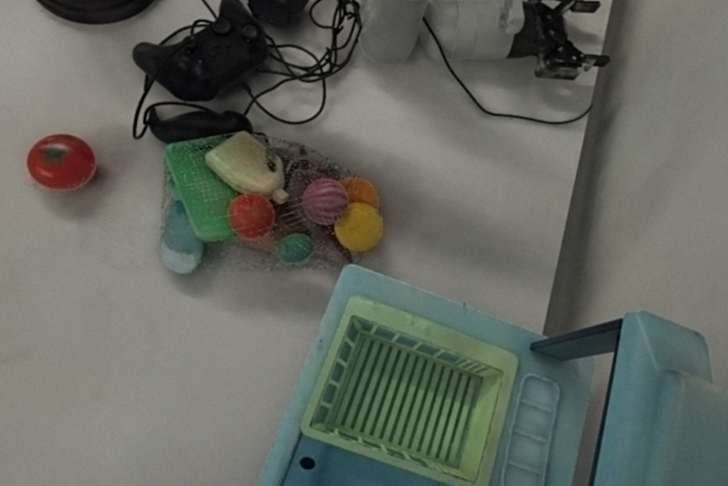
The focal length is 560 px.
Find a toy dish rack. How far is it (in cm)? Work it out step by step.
Pixel: (483, 418)
Edge pixels: (324, 362), (503, 424)
Size in the image = √((503 − 324)² + (424 − 362)²) = 189 px
Actual size ≈ 18.0 cm
Distance from the camera = focal length × actual size ÷ size in the image = 560 × 18.0 ÷ 189 = 53.3 cm
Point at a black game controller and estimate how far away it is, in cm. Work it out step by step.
Pixel: (241, 43)
Edge pixels: (183, 101), (254, 17)
Size in the image = √((254 − 183)² + (101 − 17)²) = 110 px
Actual size ≈ 13.3 cm
Distance from the camera = focal length × actual size ÷ size in the image = 560 × 13.3 ÷ 110 = 67.7 cm
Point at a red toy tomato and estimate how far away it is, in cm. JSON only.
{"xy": [46, 160], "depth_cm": 58.2}
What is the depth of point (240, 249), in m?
0.645
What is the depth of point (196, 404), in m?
0.584
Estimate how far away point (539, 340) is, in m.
0.549
